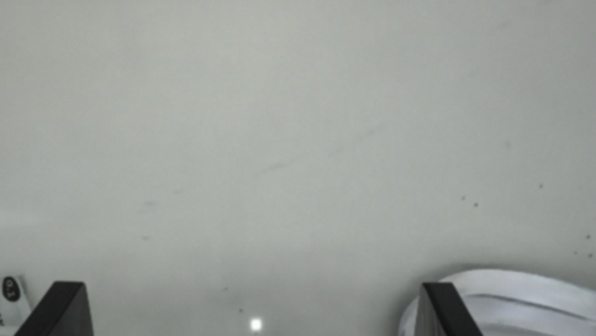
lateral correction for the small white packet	left
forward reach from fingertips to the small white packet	0.061 meters
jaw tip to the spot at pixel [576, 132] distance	0.133 meters
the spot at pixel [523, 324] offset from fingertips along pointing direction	0.032 meters
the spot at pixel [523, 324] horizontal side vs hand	right
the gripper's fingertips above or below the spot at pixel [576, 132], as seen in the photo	below
